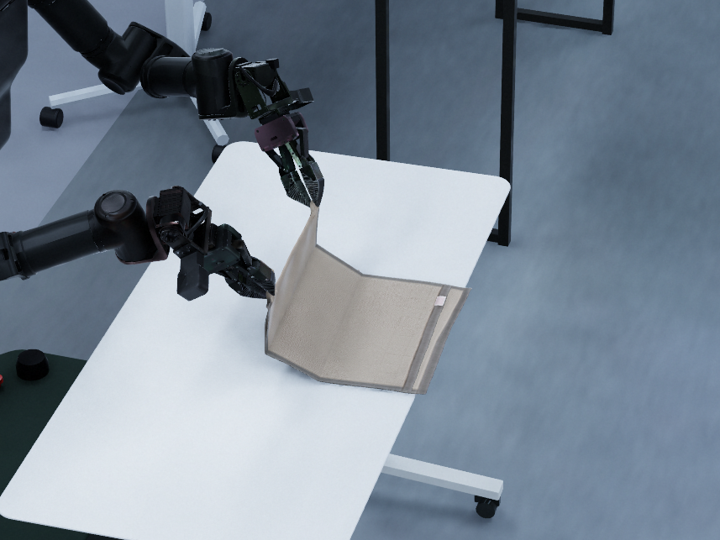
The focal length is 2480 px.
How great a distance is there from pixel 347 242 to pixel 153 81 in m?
0.476

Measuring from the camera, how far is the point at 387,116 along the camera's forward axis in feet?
19.766

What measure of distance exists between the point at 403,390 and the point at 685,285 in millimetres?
1785

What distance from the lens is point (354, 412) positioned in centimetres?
430.7

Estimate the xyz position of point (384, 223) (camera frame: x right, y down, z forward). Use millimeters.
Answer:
(47, -89, 4784)

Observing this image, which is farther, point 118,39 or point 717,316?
point 717,316

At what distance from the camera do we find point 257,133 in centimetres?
454.0

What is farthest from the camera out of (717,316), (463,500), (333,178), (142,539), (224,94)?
(717,316)

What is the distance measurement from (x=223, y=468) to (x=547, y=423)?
149.7 cm

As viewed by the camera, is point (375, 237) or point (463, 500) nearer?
point (375, 237)

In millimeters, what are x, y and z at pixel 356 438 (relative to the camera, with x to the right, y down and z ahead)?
(-6, 289, 4248)

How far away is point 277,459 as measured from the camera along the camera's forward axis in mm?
4209

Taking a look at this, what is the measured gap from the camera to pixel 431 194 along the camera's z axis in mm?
4863

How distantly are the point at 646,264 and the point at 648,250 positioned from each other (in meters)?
0.059

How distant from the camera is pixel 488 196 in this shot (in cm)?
485.2

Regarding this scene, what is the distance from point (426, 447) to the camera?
5481 millimetres

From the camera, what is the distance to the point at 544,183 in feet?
20.835
